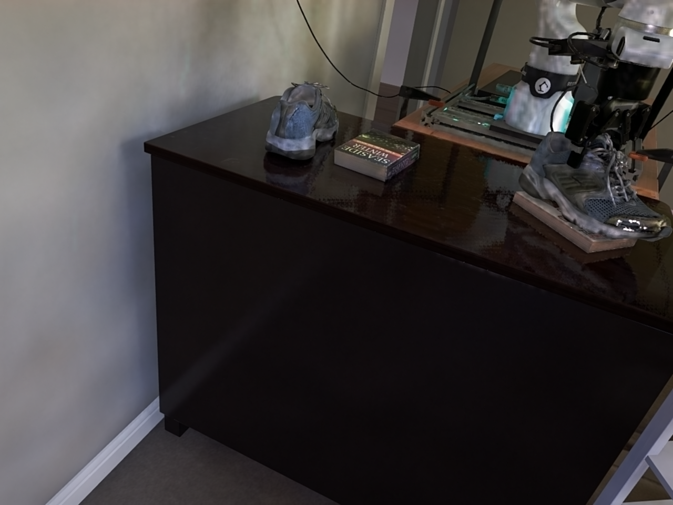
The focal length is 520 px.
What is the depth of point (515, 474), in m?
0.898
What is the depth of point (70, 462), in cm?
109.5
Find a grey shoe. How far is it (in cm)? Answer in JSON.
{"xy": [588, 198], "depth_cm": 82.0}
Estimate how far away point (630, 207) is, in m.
0.792
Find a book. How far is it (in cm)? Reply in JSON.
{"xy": [393, 152], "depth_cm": 98.2}
